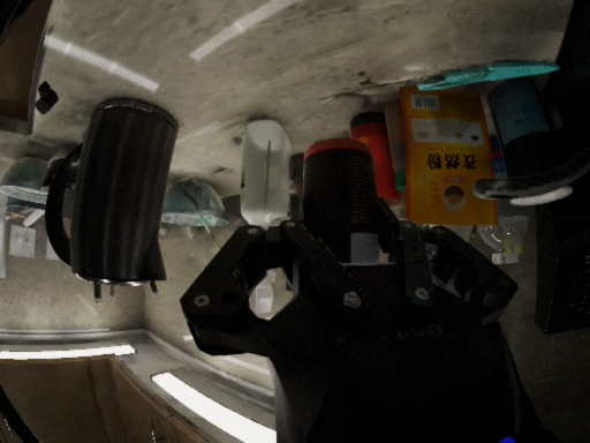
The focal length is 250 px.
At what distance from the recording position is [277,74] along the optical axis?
247 millimetres

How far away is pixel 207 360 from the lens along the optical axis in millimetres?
758

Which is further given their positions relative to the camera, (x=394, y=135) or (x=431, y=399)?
(x=394, y=135)

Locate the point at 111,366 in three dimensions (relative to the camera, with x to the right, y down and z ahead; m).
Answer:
(-0.632, 0.497, 0.608)

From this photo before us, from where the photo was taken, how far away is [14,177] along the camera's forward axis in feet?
0.98

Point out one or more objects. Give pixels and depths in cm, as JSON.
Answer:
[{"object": "white spray bottle", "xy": [266, 152], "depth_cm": 33.0}, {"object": "electric kettle", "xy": [106, 218], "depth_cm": 24.0}, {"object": "spice jar", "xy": [399, 136], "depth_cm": 26.9}]

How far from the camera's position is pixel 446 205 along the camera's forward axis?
9.63 inches

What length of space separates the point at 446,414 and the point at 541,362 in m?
0.60

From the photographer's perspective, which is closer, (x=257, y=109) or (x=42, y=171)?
(x=257, y=109)

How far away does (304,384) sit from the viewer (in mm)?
48

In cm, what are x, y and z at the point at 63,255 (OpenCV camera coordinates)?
(-33.3, 4.9, 25.5)

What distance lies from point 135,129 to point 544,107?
0.50 metres

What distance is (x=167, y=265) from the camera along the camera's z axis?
949 mm

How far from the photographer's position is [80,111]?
0.26 meters

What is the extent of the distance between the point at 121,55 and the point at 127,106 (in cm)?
8.7

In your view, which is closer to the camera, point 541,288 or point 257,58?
point 257,58

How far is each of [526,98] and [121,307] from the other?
56.30 inches

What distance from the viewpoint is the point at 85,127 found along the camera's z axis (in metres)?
0.30
